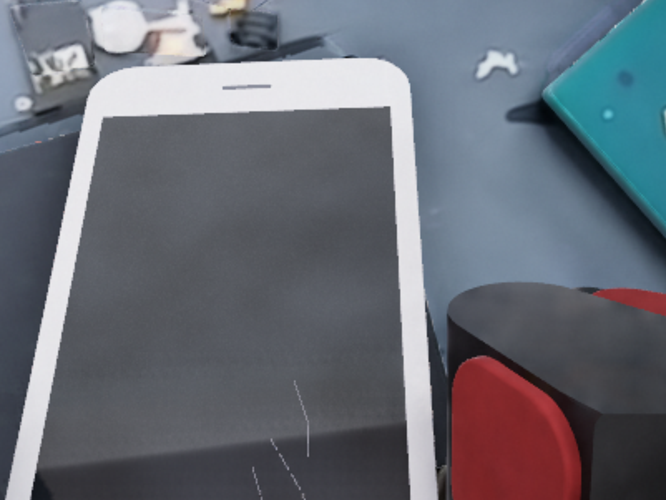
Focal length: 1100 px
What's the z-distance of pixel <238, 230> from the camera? ~23.6 cm
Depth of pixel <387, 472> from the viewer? ~19.8 cm
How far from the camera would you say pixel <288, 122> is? ~25.7 cm
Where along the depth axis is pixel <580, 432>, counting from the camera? ~15.1 cm
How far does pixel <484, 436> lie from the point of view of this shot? ~17.0 cm
